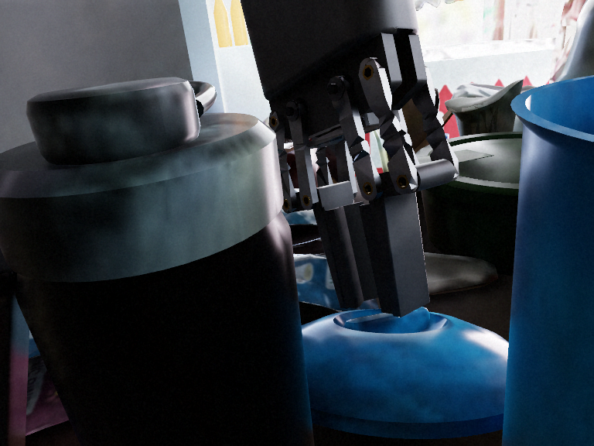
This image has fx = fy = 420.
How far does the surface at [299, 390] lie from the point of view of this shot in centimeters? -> 12.6 cm
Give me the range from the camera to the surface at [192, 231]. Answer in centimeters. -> 8.5 cm
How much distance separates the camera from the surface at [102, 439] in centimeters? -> 10.2 cm
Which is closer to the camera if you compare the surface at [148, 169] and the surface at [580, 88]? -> the surface at [148, 169]
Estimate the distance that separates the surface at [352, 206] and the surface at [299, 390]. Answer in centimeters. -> 12.0 cm
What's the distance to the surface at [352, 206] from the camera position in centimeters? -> 22.6 cm
